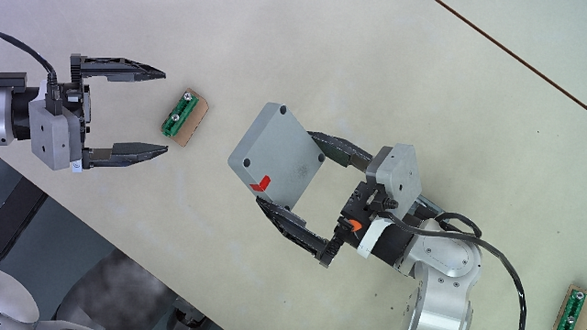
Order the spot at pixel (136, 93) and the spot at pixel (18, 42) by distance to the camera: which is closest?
spot at pixel (18, 42)
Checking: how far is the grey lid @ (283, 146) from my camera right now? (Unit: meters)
1.47
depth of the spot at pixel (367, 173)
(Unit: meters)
1.41
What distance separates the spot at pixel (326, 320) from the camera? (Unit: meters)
1.63
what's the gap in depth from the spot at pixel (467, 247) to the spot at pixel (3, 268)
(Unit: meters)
1.02
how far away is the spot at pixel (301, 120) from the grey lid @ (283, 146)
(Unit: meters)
0.18
